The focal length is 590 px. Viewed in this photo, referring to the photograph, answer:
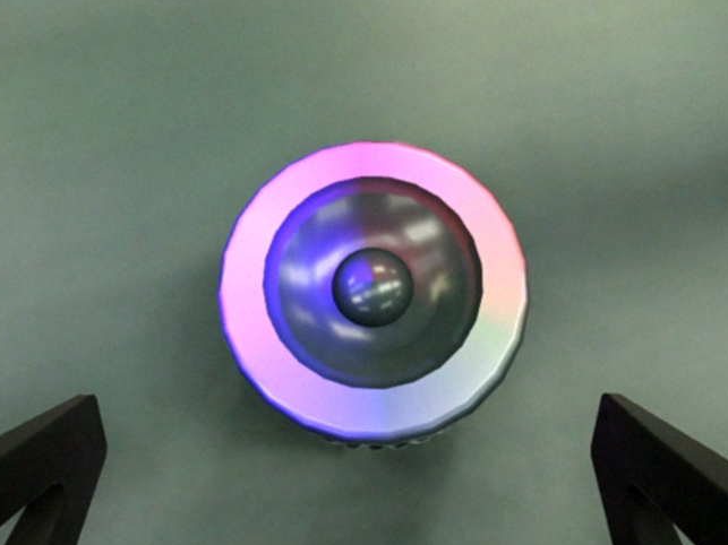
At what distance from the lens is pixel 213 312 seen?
0.570 feet

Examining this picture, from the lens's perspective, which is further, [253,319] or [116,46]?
[116,46]

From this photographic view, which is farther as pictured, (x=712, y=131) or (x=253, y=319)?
(x=712, y=131)

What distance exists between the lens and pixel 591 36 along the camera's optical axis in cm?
19.7

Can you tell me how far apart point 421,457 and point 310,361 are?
0.227ft

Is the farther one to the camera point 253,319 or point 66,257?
point 66,257

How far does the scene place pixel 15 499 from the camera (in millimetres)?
86

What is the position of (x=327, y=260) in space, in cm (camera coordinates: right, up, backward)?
(-0.7, 0.3, -11.7)

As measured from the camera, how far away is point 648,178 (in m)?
0.18

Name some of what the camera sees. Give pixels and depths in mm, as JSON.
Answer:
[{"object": "round loudspeaker", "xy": [431, 296], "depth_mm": 114}]

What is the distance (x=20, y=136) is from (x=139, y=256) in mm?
62

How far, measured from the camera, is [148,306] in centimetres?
17.4

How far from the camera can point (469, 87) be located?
19.2 centimetres

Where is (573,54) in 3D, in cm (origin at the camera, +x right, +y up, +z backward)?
(7.0, 7.4, -19.5)

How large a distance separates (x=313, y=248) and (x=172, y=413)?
0.08m

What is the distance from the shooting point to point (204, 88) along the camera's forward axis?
7.66 inches

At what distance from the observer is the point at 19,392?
0.553ft

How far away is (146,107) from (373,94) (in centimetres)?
7.6
